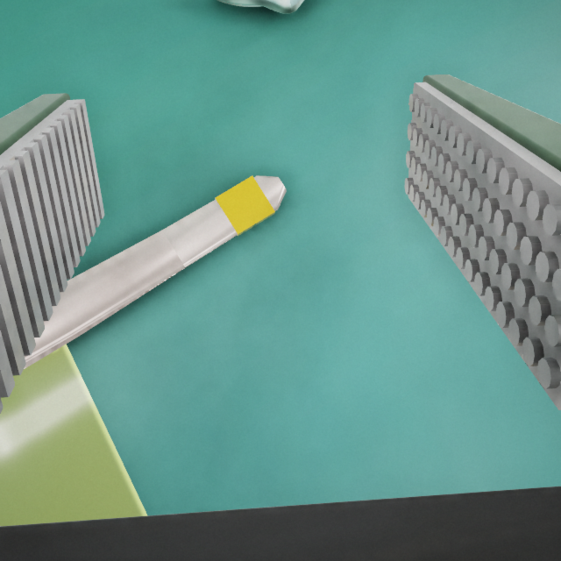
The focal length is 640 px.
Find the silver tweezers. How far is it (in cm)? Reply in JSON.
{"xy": [90, 293], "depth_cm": 13.8}
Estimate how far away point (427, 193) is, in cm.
11.1
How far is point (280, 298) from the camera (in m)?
0.15
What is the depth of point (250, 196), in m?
0.15
